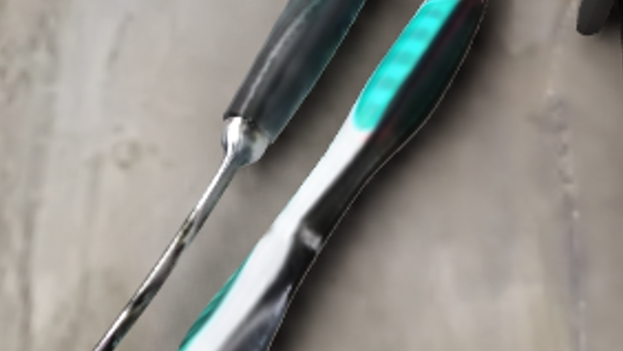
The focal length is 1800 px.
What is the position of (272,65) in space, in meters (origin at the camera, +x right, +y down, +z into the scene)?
(-0.007, -0.021, 0.337)

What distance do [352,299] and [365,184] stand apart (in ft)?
0.079

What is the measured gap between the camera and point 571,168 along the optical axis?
1.124 ft

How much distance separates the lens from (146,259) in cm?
32.8

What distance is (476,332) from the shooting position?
32.5 cm

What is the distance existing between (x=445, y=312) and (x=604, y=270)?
3.1 centimetres

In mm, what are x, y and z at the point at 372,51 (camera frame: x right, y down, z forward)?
(12, -24, 353)

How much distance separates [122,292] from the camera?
32.5 cm

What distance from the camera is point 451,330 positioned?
325 millimetres

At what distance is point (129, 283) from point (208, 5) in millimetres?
63

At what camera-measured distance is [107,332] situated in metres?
0.312

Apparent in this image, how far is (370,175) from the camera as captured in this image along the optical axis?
332 millimetres

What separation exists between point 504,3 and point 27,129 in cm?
9.8

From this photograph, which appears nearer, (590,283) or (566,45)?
(590,283)

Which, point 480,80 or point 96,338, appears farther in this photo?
point 480,80

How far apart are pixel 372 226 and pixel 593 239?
0.041 m

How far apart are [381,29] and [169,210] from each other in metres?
0.058

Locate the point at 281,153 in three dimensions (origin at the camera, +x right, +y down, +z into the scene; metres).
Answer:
(-0.006, -0.004, 0.341)

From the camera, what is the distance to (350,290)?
327mm

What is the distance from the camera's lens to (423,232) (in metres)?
0.334
